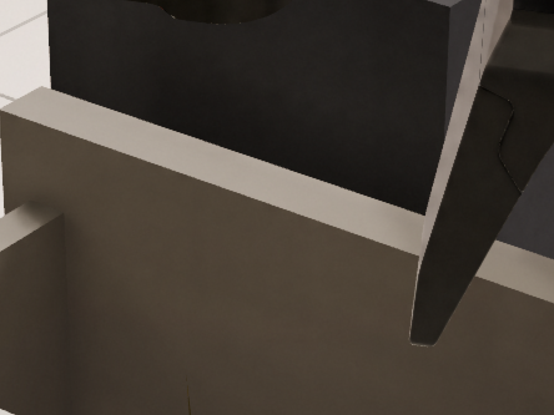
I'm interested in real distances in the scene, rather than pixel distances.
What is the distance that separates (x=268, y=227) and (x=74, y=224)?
2.69 inches

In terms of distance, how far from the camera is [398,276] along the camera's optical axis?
613 mm

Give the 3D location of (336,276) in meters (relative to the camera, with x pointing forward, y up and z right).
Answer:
(0.625, -0.017, 0.015)

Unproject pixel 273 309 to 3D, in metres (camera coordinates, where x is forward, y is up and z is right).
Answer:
(0.643, -0.027, -0.001)

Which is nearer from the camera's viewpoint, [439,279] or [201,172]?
[439,279]

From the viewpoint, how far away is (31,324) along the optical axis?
678 millimetres

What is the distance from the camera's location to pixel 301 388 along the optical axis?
2.128ft

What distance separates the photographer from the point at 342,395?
2.102ft

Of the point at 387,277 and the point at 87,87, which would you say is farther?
the point at 87,87

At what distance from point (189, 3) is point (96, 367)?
423 mm

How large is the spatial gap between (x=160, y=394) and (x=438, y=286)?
0.320 m

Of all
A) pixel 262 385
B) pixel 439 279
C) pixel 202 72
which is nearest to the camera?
pixel 439 279

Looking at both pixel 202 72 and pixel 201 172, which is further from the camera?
pixel 202 72

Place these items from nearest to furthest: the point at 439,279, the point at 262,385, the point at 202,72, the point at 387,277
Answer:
1. the point at 439,279
2. the point at 387,277
3. the point at 262,385
4. the point at 202,72

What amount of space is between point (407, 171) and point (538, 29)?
0.346m

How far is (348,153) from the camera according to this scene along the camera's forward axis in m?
0.683

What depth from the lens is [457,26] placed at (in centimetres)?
64.8

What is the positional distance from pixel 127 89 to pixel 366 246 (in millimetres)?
136

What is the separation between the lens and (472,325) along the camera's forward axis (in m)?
0.605

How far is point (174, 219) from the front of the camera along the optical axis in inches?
25.66

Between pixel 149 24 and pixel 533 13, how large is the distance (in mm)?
394

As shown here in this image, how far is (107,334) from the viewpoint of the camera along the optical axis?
2.248ft

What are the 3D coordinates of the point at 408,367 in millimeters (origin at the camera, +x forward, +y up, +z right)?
(623, -40, 33)
